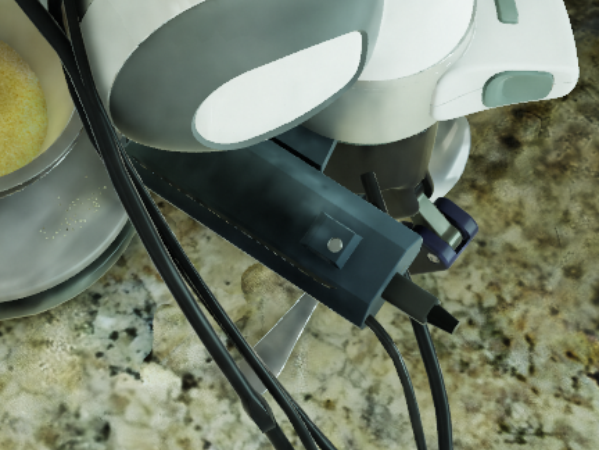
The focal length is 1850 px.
**Camera distance of the surface at <355, 142>? [centimetres] Roughly is fine.**
77 centimeters

**Camera distance of the surface at <544, 207>? [centimetres] Roughly is fine.**
99 centimeters

**Camera distance of the surface at <422, 279>? [centimetres] Roughly is fine.**
97 centimeters

**Camera distance of the surface at <81, 65>? [centimetres] Roughly is fine.**
65 centimeters

**Camera distance of the surface at <451, 6>? [centimetres] Roughly is fine.**
73 centimeters

**Camera distance of the surface at <501, 154>? [centimetres] Roughly is fine.**
101 centimeters

**Range to the surface at <455, 35>? [centimetres] Roughly is fine.**
74 centimeters

**Distance of the surface at <501, 154> relative to the surface at <422, 279>? [centimetres] Roughly is fine.**
9 centimeters

